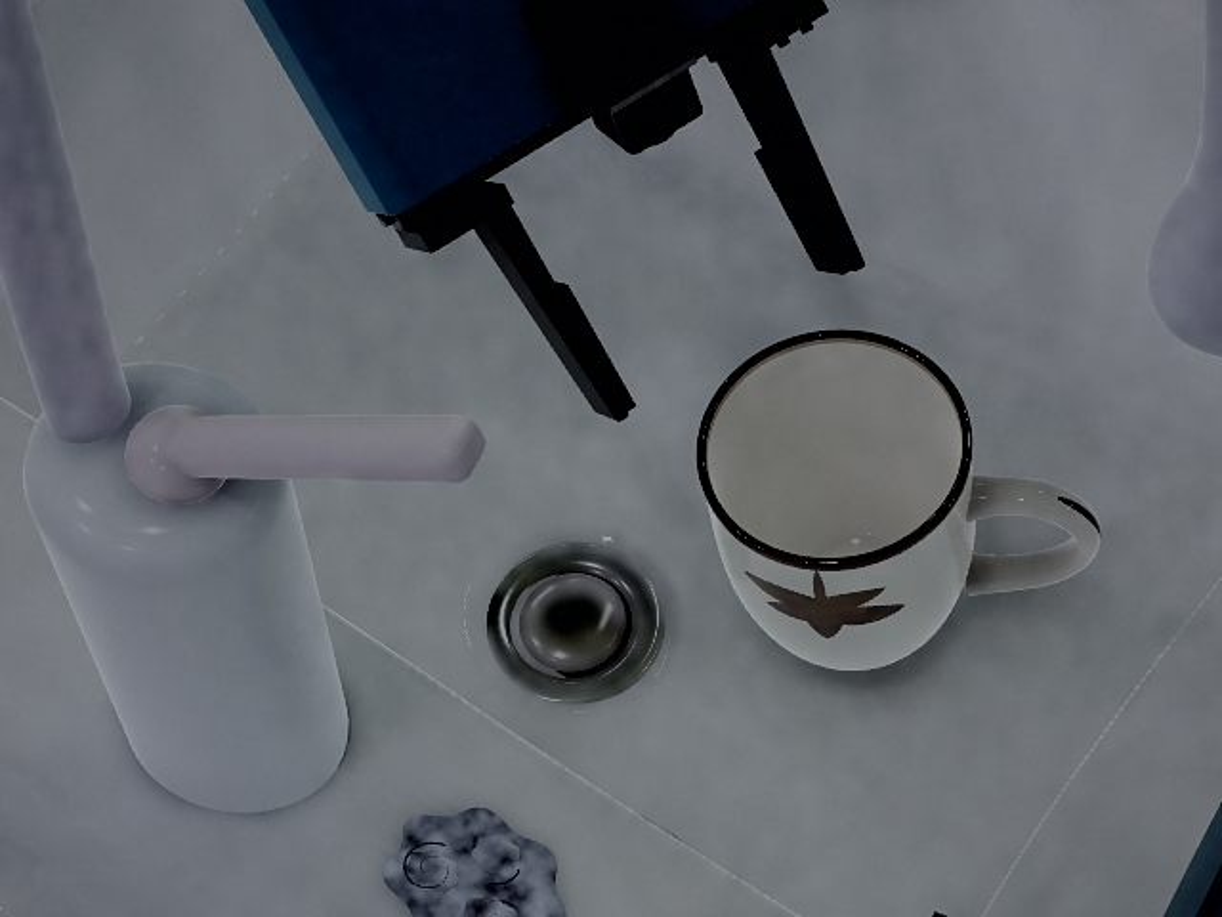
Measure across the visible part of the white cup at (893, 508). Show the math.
Real span ≈ 9.2 cm
Opposite edges: (809, 332), (946, 617)
Span in the image = √((946 - 809)² + (617 - 332)²) = 316 px
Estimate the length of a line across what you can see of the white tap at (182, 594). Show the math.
Real span ≈ 5.2 cm
Opposite edges: (84, 637), (307, 541)
Span in the image = √((307 - 84)² + (637 - 541)²) = 243 px
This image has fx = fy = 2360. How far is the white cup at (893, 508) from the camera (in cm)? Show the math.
Depth = focal length · real span / span in the image = 2360 · 9.2 / 316 = 68.7 cm
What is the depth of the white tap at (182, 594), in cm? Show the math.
Depth = focal length · real span / span in the image = 2360 · 5.2 / 243 = 50.5 cm
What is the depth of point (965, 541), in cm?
67.5
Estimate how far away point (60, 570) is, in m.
0.465
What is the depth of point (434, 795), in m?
0.547
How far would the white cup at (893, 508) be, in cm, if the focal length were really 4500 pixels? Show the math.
Depth = focal length · real span / span in the image = 4500 · 9.2 / 316 = 131.0 cm
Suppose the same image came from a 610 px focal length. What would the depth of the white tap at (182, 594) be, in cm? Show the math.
Depth = focal length · real span / span in the image = 610 · 5.2 / 243 = 13.1 cm
